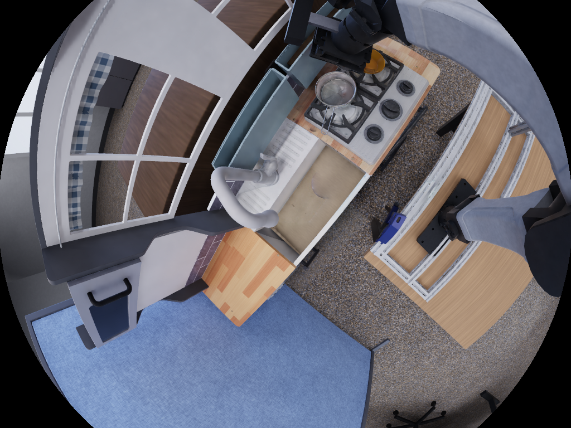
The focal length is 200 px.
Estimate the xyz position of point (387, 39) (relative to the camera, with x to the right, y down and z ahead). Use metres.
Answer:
(0.284, -0.486, 0.344)

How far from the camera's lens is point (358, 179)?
533 mm

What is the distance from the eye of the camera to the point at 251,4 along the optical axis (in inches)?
12.81

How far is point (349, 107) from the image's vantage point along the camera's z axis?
0.414 m

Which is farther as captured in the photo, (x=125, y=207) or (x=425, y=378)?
(x=425, y=378)

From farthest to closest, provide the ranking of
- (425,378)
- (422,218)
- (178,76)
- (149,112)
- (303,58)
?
(425,378) > (149,112) > (422,218) > (303,58) > (178,76)

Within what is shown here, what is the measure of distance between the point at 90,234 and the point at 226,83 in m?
0.351

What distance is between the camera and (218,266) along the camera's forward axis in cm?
66.6

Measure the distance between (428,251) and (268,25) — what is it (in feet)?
2.250

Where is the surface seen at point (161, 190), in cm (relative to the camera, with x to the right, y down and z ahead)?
(-37.8, -7.2, 52.2)

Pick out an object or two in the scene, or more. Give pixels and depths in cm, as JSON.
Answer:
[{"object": "silver metal pot", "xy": [331, 91], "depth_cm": 40.8}, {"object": "appliance door", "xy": [107, 314], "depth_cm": 26.0}, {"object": "tap spout", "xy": [217, 181], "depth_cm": 30.9}]

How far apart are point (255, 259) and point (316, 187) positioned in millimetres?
291

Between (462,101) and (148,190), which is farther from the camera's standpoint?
(462,101)

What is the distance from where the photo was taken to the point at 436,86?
67.8cm

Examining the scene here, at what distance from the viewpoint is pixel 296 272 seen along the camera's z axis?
3.746 feet

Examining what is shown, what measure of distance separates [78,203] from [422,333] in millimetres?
1566

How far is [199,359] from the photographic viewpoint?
50.8 centimetres

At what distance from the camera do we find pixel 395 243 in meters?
0.419
